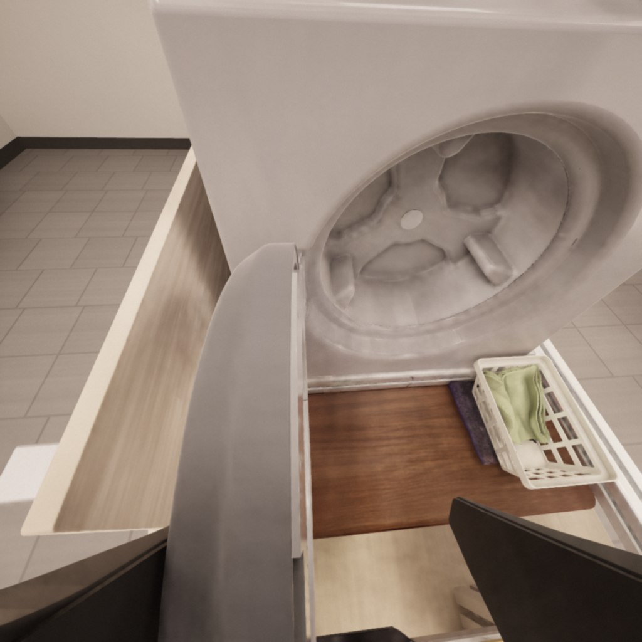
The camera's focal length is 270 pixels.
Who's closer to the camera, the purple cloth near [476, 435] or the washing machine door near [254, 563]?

the washing machine door

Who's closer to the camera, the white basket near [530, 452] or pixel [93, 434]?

pixel [93, 434]

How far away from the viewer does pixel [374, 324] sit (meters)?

roughly 0.346 m

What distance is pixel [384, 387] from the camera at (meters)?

roughly 0.403 m

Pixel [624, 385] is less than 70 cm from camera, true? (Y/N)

N

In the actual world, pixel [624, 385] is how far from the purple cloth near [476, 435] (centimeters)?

roughly 164.1 cm

